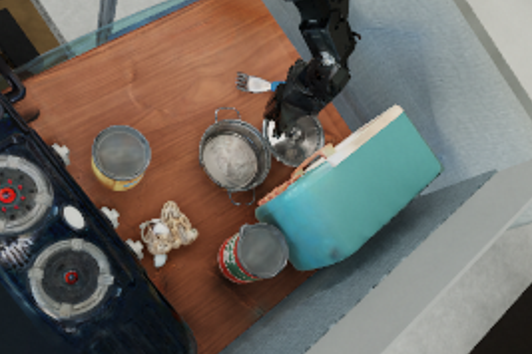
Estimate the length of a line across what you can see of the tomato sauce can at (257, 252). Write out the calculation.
Actual size ≈ 8.9 cm
Opposite edges: (219, 252), (288, 252)
Size in pixels = 288 - 219 = 69 px
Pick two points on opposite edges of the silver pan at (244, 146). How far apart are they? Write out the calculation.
Actual size ≈ 9.9 cm
Opposite edges: (201, 135), (266, 173)
Size in pixels = √((266 - 201)² + (173 - 135)²) = 75 px
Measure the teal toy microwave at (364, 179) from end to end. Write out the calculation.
Actual size ≈ 21.4 cm
Opposite edges: (285, 240), (422, 136)
Size in pixels = √((422 - 285)² + (240 - 136)²) = 172 px
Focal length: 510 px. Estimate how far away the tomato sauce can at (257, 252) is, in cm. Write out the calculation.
Distance = focal length · actual size / size in pixels = 510 · 8.9 / 69 = 65.8 cm
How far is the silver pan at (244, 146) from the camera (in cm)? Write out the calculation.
Distance = focal length · actual size / size in pixels = 510 · 9.9 / 75 = 67.3 cm
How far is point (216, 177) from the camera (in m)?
0.68
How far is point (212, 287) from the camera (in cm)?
65.4
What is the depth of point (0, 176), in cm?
55.0
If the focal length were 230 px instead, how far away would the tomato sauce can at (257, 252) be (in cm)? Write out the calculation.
Distance = focal length · actual size / size in pixels = 230 · 8.9 / 69 = 29.7 cm
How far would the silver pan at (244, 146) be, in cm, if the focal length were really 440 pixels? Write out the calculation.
Distance = focal length · actual size / size in pixels = 440 · 9.9 / 75 = 58.1 cm
